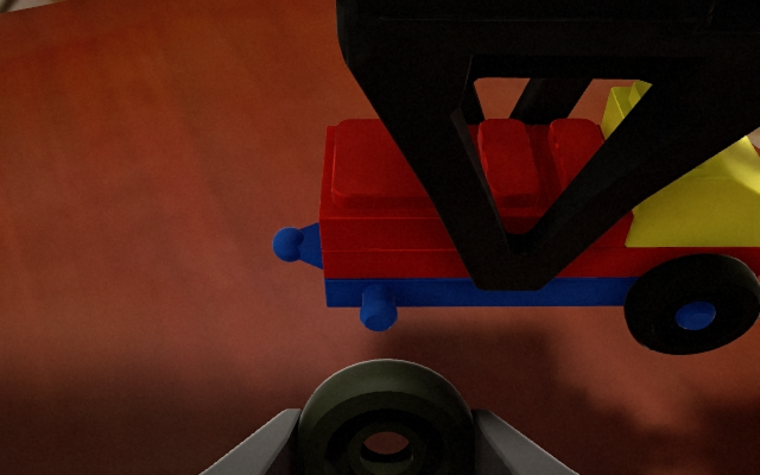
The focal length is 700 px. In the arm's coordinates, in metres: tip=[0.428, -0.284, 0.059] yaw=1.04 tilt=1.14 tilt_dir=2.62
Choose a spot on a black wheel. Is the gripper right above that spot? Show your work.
Black wheel: pixel (717, 289)
Going straight down, the gripper lands: below the image
Error right in the image ≈ 0.067 m
Error up in the image ≈ 0.037 m
Image right, in the arm's axes = (cos(yaw), sin(yaw)) = (cos(1.04), sin(1.04)) = (0.506, 0.862)
Image up, in the arm's axes = (-sin(yaw), cos(yaw)) = (-0.862, 0.506)
Move = error right × image right + error up × image up = 0.067 × (0.506, 0.862) + 0.037 × (-0.862, 0.506) = (0.002, 0.076) m
Goal = tip + move = (0.428, -0.284) + (0.002, 0.076) = (0.430, -0.208) m
Length of the move = √(0.002² + 0.076²) = 0.076 m
Lined up (within 0.02 m)? 0.076 ≥ 0.02, so no
